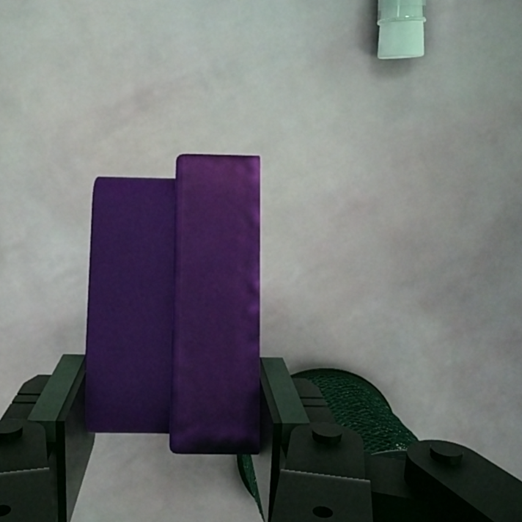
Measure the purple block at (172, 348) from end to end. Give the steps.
Real span: about 5.9 cm
Opposite edges: (172, 178), (172, 451)
Span in pixels = 451 - 178 = 273 px
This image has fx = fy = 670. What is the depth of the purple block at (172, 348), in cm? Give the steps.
Depth = focal length * real span / span in pixels = 670 * 5.9 / 273 = 14.5 cm
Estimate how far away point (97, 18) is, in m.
0.281
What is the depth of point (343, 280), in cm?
32.8
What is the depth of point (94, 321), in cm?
14.1
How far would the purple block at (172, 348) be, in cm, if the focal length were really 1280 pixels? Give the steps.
Depth = focal length * real span / span in pixels = 1280 * 5.9 / 273 = 27.7 cm
